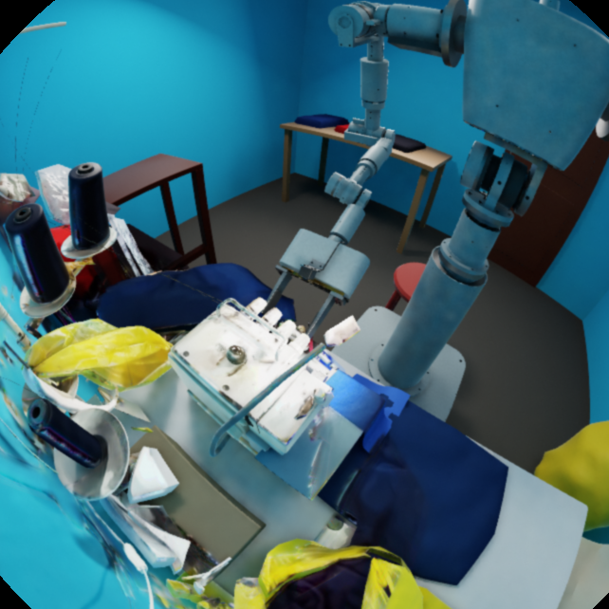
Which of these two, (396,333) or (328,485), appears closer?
(328,485)

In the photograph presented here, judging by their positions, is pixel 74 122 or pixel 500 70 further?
pixel 74 122

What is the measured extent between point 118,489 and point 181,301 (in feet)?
1.319

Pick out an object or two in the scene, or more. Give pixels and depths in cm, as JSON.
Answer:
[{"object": "yellow plastic bag", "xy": [113, 362], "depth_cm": 35.3}, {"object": "dark thread cone", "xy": [64, 433], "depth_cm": 17.9}, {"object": "flat rectangular panel", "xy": [185, 484], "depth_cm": 29.2}]

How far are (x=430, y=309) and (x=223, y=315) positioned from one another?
531 millimetres

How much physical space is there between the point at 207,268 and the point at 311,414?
472 mm

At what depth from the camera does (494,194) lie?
0.440m

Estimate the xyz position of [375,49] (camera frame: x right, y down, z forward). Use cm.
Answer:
(16.8, -63.6, 47.7)

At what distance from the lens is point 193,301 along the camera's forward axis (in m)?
0.567

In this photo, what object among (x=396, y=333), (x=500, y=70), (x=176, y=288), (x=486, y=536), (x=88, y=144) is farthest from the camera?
(x=88, y=144)

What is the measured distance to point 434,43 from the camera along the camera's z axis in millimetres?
338

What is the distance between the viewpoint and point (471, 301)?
617mm

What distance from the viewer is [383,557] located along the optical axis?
0.281 m

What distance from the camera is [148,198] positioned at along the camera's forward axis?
1.838 meters

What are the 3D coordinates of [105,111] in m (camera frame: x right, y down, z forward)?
(-1.273, -1.244, 1.172)

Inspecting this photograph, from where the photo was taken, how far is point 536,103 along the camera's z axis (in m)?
0.261

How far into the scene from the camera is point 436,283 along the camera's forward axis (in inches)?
24.60

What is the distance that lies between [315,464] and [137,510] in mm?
250
